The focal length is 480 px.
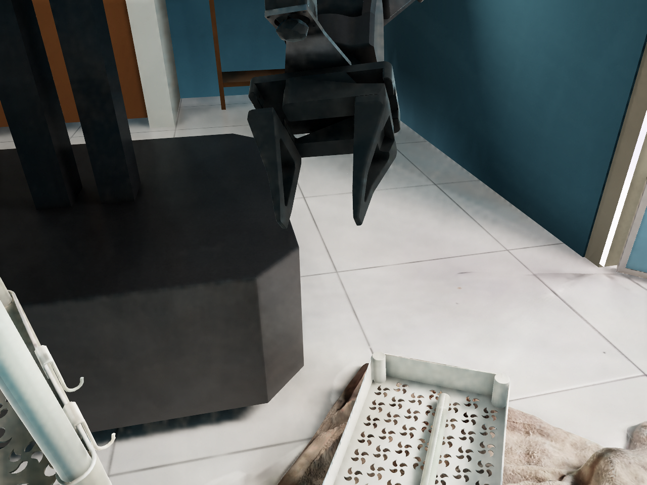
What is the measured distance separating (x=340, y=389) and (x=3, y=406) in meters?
0.49

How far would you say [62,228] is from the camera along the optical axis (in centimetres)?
68.9

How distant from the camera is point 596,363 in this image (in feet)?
2.55

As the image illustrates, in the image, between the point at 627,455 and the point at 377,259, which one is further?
the point at 377,259

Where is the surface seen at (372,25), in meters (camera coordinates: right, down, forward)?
(0.034, -0.154, 0.343)

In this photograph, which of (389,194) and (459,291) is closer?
(459,291)

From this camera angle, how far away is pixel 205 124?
2060mm

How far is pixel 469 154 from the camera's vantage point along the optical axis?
1.51 metres

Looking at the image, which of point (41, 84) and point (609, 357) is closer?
point (41, 84)

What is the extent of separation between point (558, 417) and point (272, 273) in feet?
1.50

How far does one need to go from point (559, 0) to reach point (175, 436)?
1.13m

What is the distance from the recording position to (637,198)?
37.81 inches

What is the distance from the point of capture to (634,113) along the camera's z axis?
0.90 meters

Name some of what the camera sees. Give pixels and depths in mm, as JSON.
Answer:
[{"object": "white perforated shelf", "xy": [478, 387], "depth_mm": 669}]

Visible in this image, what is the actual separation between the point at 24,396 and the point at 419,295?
80.9 centimetres

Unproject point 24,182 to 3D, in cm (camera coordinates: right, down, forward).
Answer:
(-52.1, -10.5, 84.5)

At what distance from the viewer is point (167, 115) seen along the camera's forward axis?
200.5cm

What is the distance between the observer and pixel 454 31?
1.51 metres
